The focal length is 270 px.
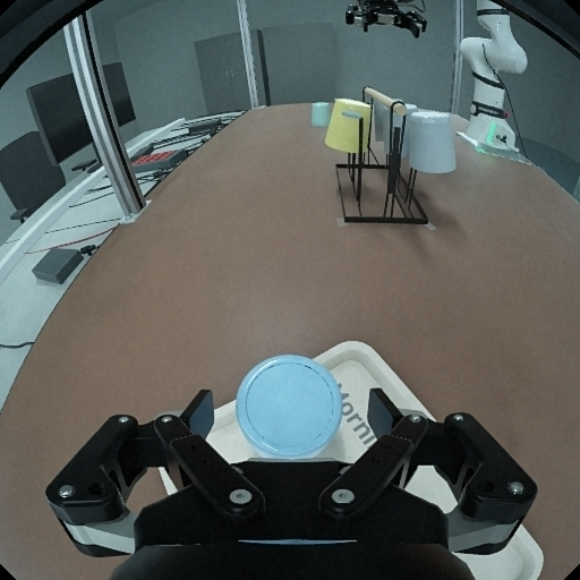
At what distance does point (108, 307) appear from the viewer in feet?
1.063

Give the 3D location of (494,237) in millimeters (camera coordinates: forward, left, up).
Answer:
(357, -334, 86)

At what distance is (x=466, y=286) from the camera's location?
295 mm

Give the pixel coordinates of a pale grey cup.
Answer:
[433,126]

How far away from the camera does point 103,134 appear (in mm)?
364

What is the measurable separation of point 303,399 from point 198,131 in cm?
121.0

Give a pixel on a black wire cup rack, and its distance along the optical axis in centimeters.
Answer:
[392, 153], 31.5 centimeters

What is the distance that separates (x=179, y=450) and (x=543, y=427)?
30.5 cm

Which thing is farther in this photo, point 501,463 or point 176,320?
point 176,320

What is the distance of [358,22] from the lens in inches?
12.18

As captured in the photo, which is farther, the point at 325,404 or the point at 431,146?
the point at 431,146

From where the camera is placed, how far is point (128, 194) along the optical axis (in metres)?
0.462

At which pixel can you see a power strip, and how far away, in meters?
[152, 162], 0.708 meters

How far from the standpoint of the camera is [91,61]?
26.5 centimetres

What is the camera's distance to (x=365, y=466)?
66mm

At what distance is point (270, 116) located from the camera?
1071mm

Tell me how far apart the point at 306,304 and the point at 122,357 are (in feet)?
0.720

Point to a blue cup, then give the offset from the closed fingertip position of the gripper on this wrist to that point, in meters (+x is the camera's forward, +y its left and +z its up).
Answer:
(276, 412), offset (-0.023, 0.007, 0.000)

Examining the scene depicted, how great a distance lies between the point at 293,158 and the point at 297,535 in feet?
2.261

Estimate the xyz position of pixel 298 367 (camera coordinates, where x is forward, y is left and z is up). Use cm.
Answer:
(14.7, -0.5, -4.3)

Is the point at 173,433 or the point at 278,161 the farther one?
the point at 278,161

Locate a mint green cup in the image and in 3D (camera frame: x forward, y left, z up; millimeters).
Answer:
(322,110), at (814, -113, 626)
